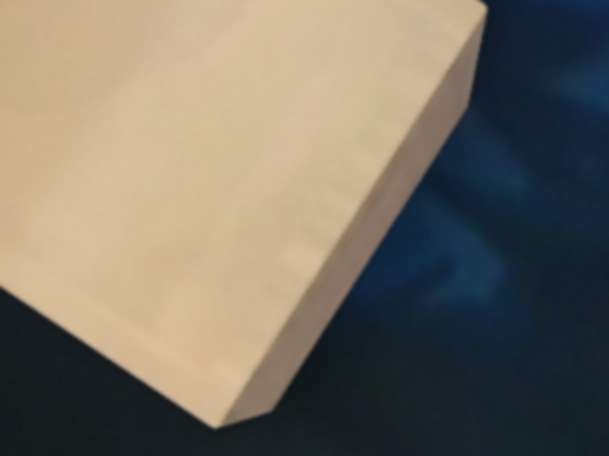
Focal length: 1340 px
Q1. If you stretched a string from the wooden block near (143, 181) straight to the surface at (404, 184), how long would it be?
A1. About 1.9 inches.

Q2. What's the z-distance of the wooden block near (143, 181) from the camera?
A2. About 6.2 inches.

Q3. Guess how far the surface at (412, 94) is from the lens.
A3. About 6.1 inches.

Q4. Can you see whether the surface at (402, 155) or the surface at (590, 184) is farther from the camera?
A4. The surface at (590, 184).

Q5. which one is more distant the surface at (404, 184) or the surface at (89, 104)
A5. The surface at (404, 184).

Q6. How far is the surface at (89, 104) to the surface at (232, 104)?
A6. About 0.7 inches.

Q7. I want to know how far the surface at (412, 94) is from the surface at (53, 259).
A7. About 1.8 inches.

